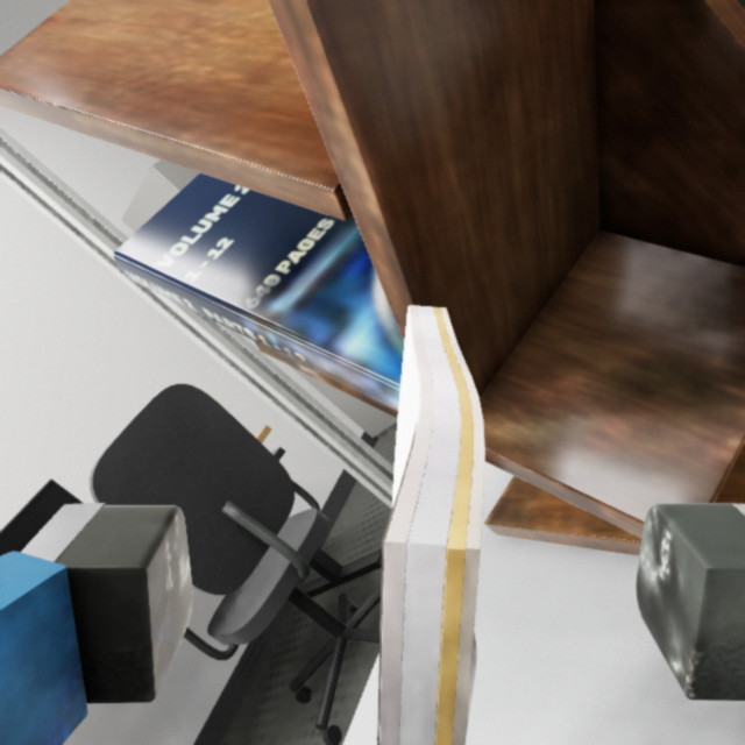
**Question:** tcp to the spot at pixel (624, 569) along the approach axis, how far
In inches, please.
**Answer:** 8.1 inches.

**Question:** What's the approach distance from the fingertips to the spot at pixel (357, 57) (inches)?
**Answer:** 4.6 inches.

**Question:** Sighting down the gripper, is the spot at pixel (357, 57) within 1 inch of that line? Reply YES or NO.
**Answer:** NO.

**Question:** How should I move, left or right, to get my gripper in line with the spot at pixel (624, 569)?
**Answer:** Right.

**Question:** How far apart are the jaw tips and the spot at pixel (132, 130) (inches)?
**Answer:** 9.7 inches.

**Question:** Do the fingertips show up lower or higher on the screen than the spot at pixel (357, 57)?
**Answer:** Lower.

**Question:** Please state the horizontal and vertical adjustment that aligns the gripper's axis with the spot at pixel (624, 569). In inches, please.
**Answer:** Right 4.5 inches / down 5.4 inches.

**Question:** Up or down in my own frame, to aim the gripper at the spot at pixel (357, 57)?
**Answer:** Up.

